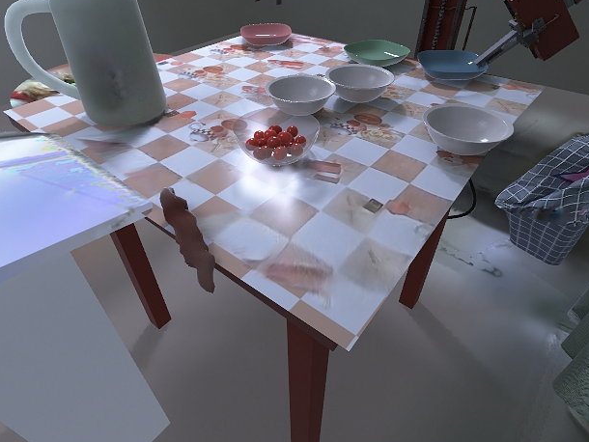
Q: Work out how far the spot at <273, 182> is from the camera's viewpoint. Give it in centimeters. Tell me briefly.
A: I'd say 54.3 centimeters.
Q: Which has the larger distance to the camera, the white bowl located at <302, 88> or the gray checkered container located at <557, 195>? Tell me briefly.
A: That's the gray checkered container.
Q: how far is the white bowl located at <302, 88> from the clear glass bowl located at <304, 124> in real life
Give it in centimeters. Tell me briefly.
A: Roughly 18.0 centimeters.
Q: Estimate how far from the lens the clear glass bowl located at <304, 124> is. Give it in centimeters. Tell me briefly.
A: The depth is 60.6 centimeters.
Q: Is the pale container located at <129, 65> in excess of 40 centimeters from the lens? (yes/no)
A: Yes
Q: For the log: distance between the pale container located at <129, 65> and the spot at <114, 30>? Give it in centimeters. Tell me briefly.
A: I get 5.5 centimeters.
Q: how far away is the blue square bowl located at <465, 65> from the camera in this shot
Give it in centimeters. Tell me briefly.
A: Approximately 88.5 centimeters.
